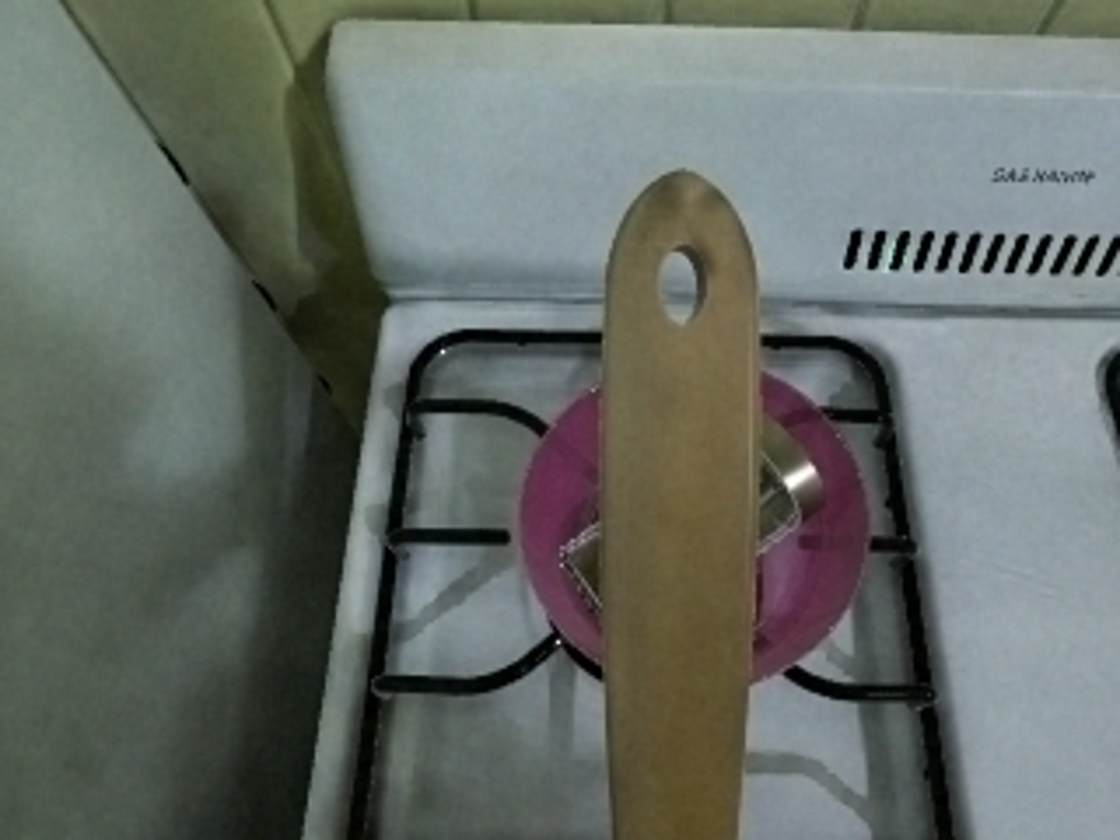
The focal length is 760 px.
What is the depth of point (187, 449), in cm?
30.5
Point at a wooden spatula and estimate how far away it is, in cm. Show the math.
Position in the image: (677, 474)
Opposite edges: (606, 729), (745, 729)
Apparent size = 745 - 606 = 139 px
True size ~ 2.2 cm
Distance = focal length * true size / apparent size = 760 * 2.2 / 139 = 12.0 cm
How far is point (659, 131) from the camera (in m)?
0.317
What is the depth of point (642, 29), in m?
0.311
